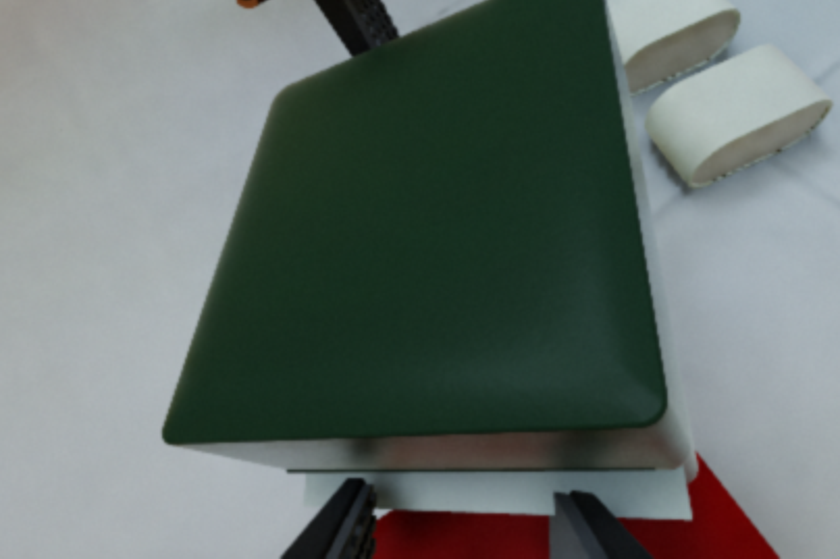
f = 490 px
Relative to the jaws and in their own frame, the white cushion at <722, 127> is 0.123 m right, 0.133 m up and 0.106 m forward.
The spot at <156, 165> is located 0.342 m from the end effector's fingertips.
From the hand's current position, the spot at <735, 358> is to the right.
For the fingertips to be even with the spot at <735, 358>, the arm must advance 0.110 m.
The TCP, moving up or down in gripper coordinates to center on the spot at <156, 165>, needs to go 0.150 m up.
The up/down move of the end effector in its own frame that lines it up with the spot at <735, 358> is 0.027 m up.
